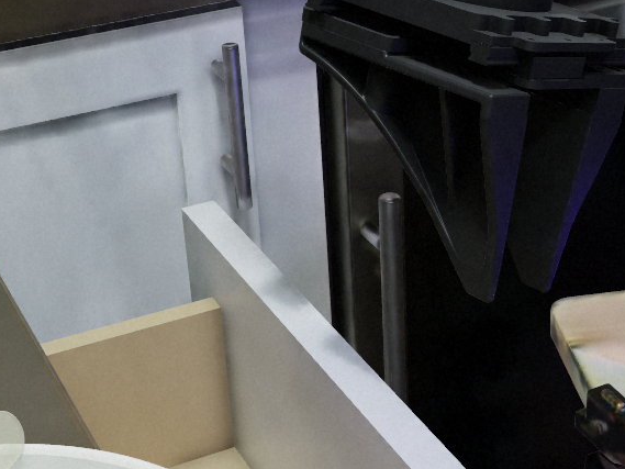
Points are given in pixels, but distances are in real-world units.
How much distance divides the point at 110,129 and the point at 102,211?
0.215 ft

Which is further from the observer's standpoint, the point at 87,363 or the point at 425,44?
the point at 87,363

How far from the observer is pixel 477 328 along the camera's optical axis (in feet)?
4.20

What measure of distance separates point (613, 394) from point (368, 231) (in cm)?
45.4

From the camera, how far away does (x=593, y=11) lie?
3.888ft

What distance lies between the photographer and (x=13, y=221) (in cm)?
104.6

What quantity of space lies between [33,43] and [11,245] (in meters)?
0.15

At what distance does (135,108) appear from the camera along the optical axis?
3.444 ft

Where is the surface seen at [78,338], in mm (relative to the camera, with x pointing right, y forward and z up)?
(-116, 710, -52)

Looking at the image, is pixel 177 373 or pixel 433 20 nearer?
pixel 433 20

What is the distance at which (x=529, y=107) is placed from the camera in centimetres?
53.3

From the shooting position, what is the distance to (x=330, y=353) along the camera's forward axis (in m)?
0.62

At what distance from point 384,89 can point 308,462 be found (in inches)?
8.44

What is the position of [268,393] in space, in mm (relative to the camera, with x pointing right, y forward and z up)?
(-21, 692, -78)

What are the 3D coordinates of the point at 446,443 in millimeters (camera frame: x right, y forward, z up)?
(126, 1323, -196)

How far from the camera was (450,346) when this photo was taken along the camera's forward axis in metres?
1.27

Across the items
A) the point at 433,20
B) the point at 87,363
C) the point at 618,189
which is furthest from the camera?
the point at 618,189

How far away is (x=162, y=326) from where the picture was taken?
719 millimetres

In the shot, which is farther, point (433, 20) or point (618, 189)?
point (618, 189)

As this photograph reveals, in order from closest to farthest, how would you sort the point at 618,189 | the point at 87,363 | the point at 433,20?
the point at 433,20, the point at 87,363, the point at 618,189

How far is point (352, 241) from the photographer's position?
3.864ft

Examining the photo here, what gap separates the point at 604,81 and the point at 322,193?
65.7 cm

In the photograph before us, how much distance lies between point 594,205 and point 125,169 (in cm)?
44.8
